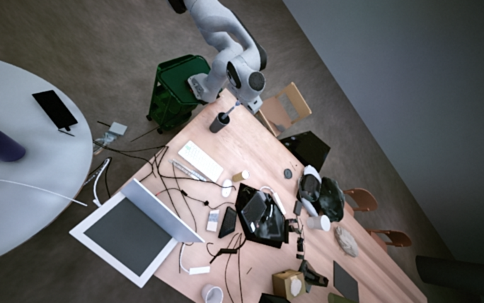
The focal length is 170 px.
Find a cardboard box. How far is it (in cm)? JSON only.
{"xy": [283, 280], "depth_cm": 97.1}
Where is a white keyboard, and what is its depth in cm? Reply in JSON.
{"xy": [207, 166], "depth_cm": 103.8}
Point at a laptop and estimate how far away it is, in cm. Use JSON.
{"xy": [144, 235], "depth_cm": 76.6}
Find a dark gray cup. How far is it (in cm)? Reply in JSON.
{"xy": [213, 129], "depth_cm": 109.8}
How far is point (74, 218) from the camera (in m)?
1.199
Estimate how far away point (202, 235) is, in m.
0.913
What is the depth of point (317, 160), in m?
1.666
